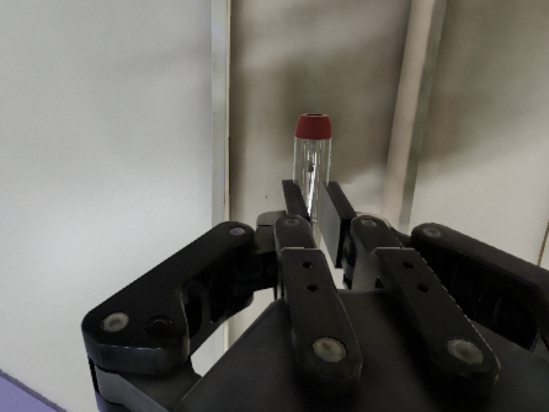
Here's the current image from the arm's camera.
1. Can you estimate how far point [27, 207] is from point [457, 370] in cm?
20.0
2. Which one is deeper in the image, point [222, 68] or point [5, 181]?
point [5, 181]
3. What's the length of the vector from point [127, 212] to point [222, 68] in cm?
9.4
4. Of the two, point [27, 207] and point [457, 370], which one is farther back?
point [27, 207]
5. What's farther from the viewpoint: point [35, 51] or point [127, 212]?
point [127, 212]
